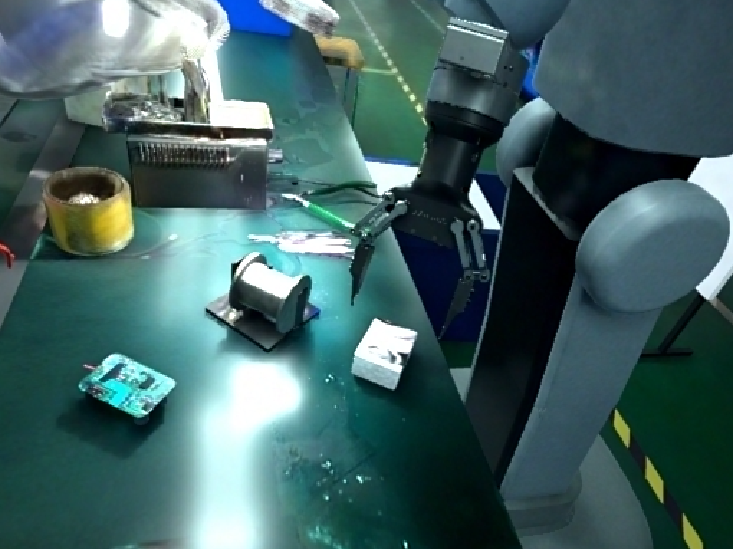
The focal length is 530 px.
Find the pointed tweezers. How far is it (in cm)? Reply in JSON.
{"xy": [299, 242], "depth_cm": 64.4}
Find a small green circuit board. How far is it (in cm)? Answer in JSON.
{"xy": [132, 391], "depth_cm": 41.7}
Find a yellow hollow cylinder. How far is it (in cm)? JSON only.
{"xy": [105, 226], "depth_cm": 53.9}
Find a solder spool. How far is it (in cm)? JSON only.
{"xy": [270, 303], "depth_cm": 48.5}
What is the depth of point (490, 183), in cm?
165.8
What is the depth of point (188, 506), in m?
0.378
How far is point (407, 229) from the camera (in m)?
0.472
